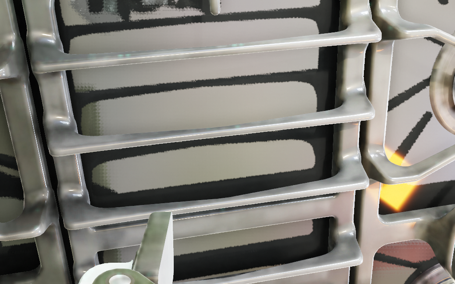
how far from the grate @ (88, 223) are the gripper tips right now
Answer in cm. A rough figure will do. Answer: 19 centimetres.
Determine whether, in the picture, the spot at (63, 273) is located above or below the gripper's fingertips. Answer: Below.
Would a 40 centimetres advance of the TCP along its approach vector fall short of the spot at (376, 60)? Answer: No.
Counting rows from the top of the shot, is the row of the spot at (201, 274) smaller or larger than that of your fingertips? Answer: Larger.
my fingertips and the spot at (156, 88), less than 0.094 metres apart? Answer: No.
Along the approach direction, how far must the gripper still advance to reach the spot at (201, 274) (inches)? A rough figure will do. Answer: 8 inches.
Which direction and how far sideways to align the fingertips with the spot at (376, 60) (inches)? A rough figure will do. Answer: 3 inches to the right.
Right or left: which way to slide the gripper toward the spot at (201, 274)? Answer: Left.
